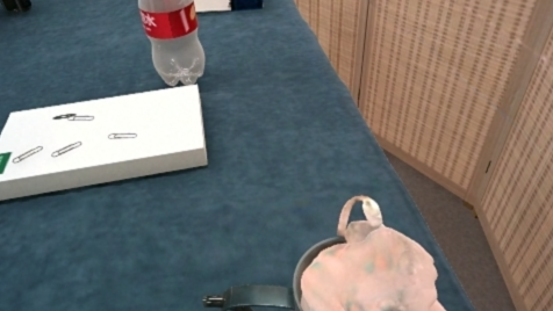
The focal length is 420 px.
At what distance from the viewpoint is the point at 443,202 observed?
1327 millimetres

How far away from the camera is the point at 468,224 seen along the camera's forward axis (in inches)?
49.50

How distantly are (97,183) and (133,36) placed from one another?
0.312m

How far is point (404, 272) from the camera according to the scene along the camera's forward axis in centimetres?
18.3

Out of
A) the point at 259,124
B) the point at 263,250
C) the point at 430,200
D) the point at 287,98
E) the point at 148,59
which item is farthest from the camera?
the point at 430,200

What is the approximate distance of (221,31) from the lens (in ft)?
2.002

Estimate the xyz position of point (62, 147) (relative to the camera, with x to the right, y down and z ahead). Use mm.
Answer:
(-199, -7, 386)

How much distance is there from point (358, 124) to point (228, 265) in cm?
20.3

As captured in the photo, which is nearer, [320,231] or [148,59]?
[320,231]

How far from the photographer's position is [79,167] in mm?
364

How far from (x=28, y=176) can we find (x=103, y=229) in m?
0.087

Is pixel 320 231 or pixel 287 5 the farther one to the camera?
pixel 287 5

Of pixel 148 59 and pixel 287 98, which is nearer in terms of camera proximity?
pixel 287 98

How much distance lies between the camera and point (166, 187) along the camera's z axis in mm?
372

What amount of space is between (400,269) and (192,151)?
238 millimetres

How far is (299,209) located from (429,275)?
0.170m

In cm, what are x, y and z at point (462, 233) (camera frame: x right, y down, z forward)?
(53.9, 22.7, 123.3)

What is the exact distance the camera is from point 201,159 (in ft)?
1.266

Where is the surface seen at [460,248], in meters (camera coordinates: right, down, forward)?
(0.516, 0.263, 1.194)

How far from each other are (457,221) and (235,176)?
3.526 feet

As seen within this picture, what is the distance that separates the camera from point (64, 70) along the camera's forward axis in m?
0.546

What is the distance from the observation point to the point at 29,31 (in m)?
0.645

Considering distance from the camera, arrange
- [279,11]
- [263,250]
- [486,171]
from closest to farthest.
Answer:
1. [263,250]
2. [279,11]
3. [486,171]
